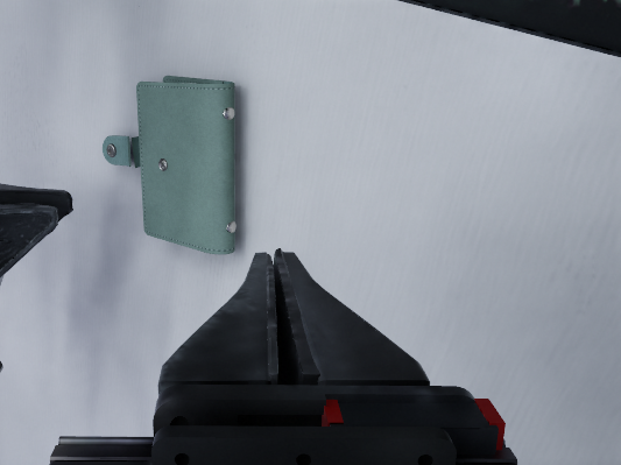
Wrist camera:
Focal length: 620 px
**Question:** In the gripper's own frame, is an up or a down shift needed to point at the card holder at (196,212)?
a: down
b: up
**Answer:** a

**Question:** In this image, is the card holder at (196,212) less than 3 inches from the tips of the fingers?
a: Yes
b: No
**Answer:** b

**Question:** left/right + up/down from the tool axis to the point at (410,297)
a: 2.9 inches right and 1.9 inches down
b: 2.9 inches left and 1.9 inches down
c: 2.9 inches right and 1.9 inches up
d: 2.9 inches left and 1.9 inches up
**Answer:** a

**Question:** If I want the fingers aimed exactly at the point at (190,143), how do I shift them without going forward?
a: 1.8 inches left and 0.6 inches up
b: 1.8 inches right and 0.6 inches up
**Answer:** a

